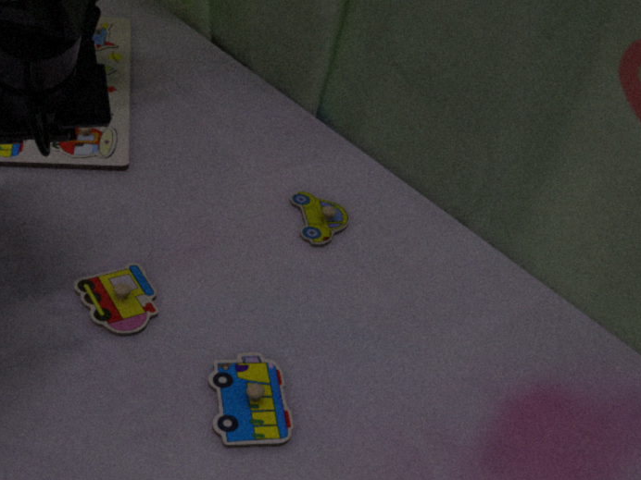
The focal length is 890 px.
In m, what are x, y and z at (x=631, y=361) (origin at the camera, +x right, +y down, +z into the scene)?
(0.246, 0.096, 0.712)

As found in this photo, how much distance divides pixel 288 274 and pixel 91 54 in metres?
0.24

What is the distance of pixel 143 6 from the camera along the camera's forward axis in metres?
1.06

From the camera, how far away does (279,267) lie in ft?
2.39

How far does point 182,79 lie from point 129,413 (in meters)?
0.46

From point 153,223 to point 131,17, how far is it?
15.30 inches

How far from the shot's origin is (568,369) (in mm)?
692

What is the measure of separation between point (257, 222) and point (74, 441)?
27.4 cm

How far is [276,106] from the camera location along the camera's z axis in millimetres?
930

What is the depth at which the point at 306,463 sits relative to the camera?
1.899 feet

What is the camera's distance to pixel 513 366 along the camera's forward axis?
2.244ft

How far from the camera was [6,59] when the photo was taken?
0.48 m

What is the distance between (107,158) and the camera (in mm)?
797

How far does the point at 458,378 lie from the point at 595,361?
121 mm

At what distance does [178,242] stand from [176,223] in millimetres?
26

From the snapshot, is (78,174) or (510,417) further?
(78,174)

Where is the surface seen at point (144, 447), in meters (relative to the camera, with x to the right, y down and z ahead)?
(-0.113, 0.133, 0.567)

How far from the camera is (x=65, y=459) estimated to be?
1.802 feet

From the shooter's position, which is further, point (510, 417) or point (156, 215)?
point (156, 215)

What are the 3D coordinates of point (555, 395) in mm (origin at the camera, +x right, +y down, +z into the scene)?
(175, 116, 667)
